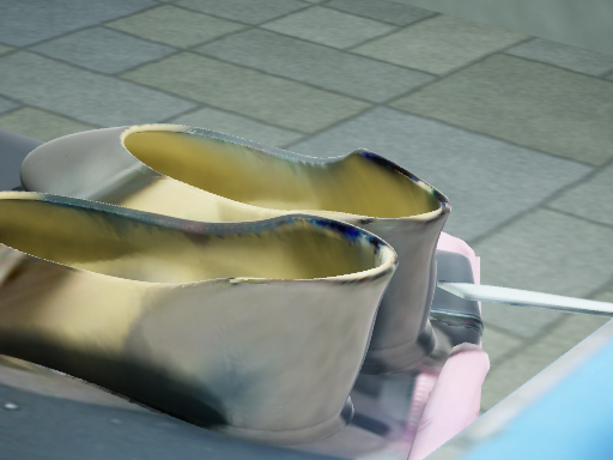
Is the distance from the camera to pixel [323, 186] greater than the distance to the shiny gold-beige shoe at pixel [229, 290]?
Answer:
Yes
I wonder if pixel [497, 297] is further away from the camera than pixel [98, 455].
Answer:
Yes
Please give distance of pixel [98, 455] from the shiny gold-beige shoe at pixel [229, 290]. Round it. Tell me briefly.
Answer:
Straight line: 3in.
Estimate the distance between the camera and pixel [128, 433]. Round it. Tell me briefly.
Answer:
26in, roughly.
Measure the straight-line distance from pixel [497, 297] to pixel [138, 433]. Round it. Tell me briefly.
Answer:
Best guess: 7in.
Tell me the distance from the viewpoint to pixel [138, 433]. Round it. Tell me briefly.
Answer:
26in, roughly.
Tell me the distance between the camera and pixel [370, 309]. Round it. Answer in a sentence.
Answer:
I'd estimate 26in.
